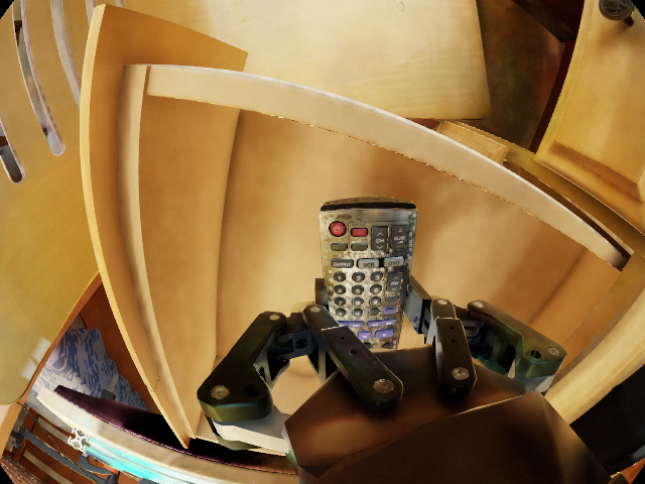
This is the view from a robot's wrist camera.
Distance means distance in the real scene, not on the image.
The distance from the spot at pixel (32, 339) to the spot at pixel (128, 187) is 15 cm.
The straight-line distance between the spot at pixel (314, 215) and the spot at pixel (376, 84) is 23 cm.
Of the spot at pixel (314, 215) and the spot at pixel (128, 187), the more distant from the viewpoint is the spot at pixel (314, 215).
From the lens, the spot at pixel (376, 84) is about 31 cm away.
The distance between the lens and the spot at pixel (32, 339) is 9 cm.
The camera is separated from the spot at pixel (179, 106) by 8 cm.
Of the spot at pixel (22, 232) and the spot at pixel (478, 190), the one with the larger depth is the spot at pixel (478, 190).
